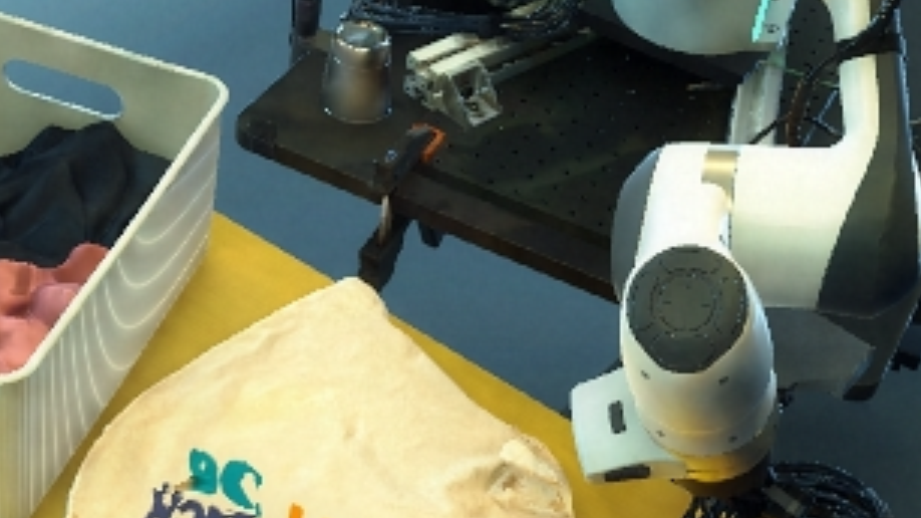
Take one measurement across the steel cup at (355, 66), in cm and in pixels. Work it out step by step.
True size ≈ 8.7 cm
Edges: (355, 21), (355, 122)
Size in the image = 122 - 21 = 101 px
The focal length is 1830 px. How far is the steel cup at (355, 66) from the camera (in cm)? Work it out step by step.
Depth = focal length * true size / size in the image = 1830 * 8.7 / 101 = 157.6 cm
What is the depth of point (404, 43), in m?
1.710
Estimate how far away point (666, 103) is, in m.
1.696
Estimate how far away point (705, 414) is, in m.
1.054
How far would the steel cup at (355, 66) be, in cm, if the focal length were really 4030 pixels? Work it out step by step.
Depth = focal length * true size / size in the image = 4030 * 8.7 / 101 = 347.1 cm
